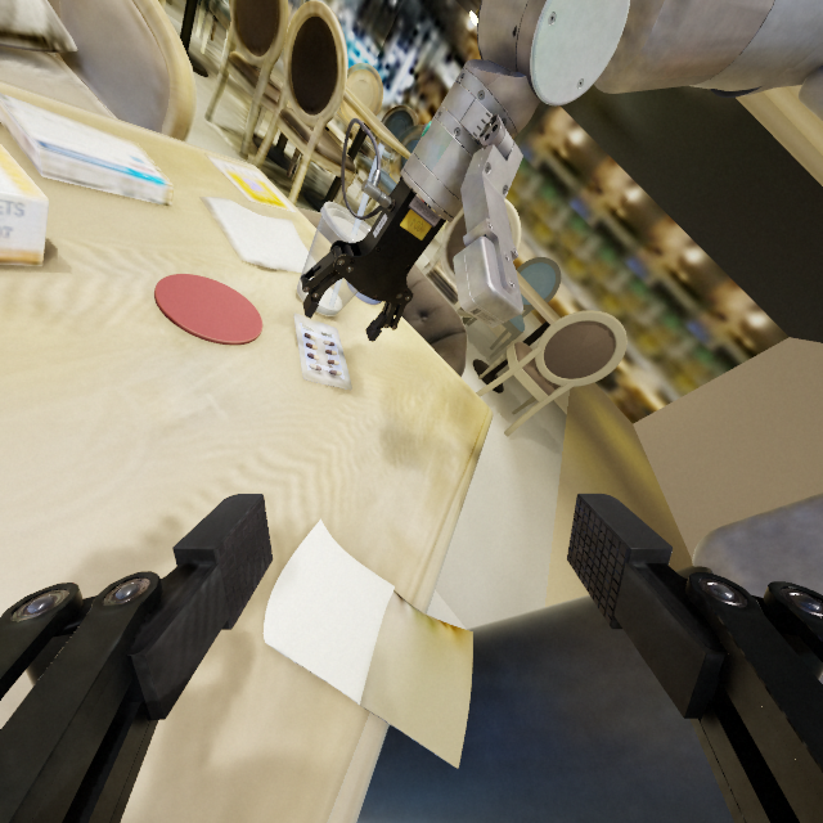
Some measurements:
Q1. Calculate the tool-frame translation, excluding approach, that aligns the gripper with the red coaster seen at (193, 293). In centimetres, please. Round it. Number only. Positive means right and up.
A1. [-21, 7]

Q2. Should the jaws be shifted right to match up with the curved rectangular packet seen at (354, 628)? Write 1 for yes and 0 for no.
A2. 0

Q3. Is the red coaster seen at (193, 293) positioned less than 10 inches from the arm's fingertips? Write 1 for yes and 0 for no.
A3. 0

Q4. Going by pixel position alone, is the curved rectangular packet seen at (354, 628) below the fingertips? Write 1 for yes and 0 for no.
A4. 1

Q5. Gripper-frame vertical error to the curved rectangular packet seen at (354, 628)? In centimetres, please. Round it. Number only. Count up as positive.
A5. -15

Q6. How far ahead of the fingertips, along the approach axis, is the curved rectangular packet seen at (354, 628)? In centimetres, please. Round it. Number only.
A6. 10

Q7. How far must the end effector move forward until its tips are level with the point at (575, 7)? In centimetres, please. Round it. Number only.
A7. 16

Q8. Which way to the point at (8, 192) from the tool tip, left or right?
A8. left

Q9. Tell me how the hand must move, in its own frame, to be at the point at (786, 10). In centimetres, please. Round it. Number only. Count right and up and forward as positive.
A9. [26, 26, 23]

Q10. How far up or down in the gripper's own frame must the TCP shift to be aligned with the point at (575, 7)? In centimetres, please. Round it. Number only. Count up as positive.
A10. 21

